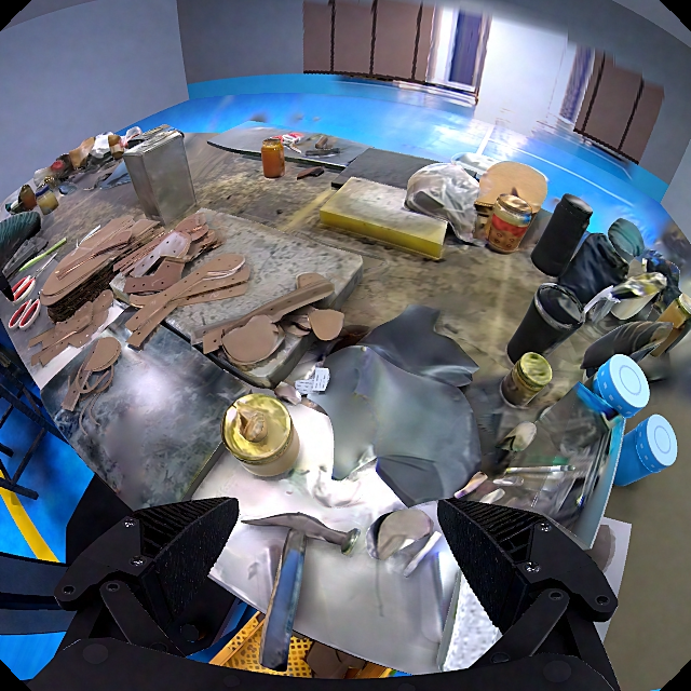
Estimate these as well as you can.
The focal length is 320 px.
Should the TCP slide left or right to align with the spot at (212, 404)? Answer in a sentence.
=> To reach the spot at (212, 404), the hand has to go left.
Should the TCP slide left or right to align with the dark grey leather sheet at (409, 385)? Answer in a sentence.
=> To reach the dark grey leather sheet at (409, 385), the hand has to go right.
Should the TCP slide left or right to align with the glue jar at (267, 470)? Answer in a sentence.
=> To reach the glue jar at (267, 470), the hand has to go left.
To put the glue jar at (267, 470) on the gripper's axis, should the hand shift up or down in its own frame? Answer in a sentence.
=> In the end effector's frame, the vertical direction toward the glue jar at (267, 470) is down.
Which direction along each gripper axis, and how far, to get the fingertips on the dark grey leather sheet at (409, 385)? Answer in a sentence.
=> In gripper coordinates, the offset from the fingertips to the dark grey leather sheet at (409, 385) is 9.3 cm to the right, 2.9 cm up and 28.8 cm forward.
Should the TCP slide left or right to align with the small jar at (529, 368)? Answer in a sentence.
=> To reach the small jar at (529, 368), the hand has to go right.
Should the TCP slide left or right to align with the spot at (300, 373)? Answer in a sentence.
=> To reach the spot at (300, 373), the hand has to go left.
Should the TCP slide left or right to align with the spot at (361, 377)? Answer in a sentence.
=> To reach the spot at (361, 377), the hand has to go right.
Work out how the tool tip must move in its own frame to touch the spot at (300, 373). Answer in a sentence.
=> Measured from the fingertips in the tool frame, the spot at (300, 373) lies 6.5 cm to the left, 4.5 cm up and 33.6 cm forward.
